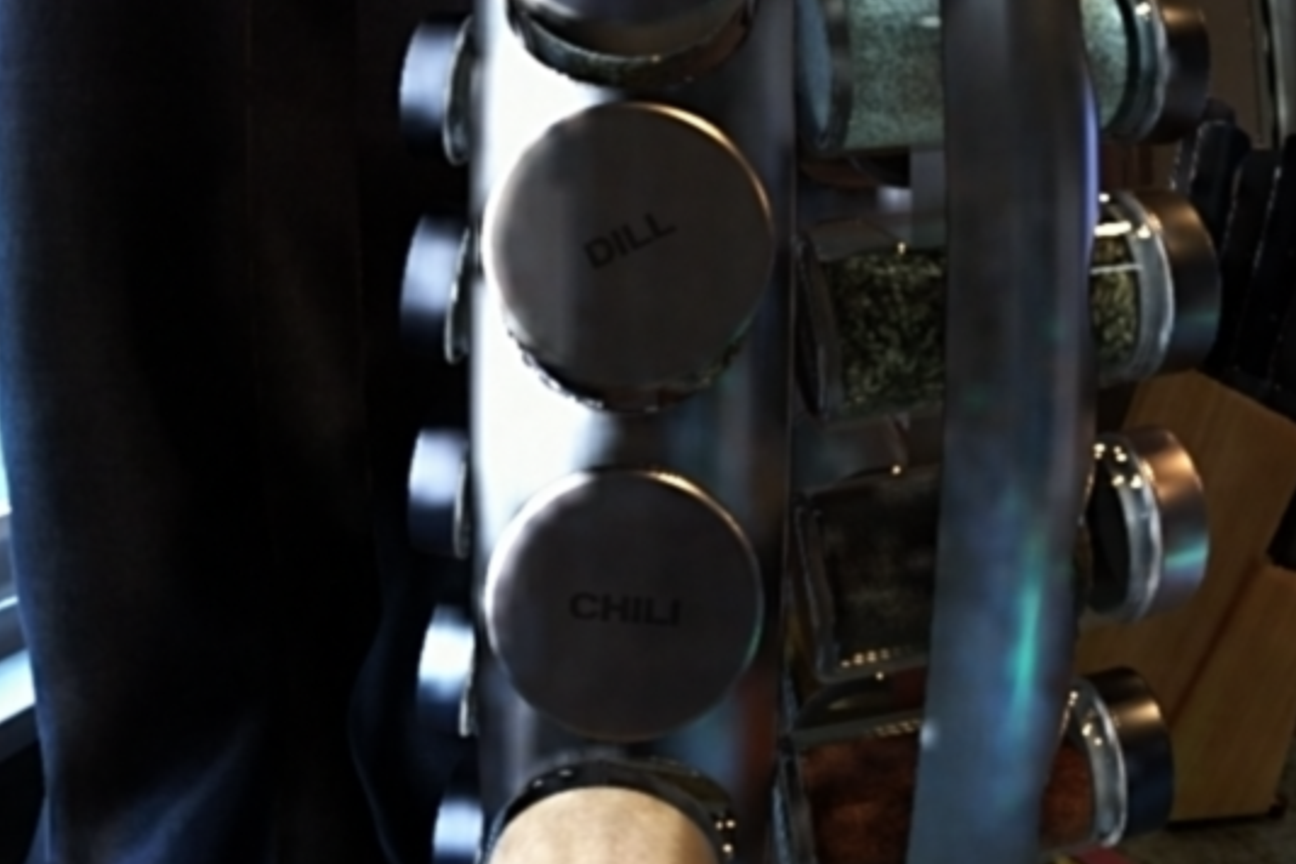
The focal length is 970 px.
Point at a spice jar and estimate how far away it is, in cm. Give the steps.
Location: (600, 246)
Edges: (497, 310), (759, 179)
Apparent size = sqrt((759 - 497)**2 + (310 - 179)**2) = 293 px
Physical size ~ 4.4 cm
Depth = focal length * physical size / apparent size = 970 * 4.4 / 293 = 14.6 cm
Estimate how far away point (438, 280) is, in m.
0.245
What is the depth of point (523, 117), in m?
0.168
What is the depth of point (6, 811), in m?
0.333
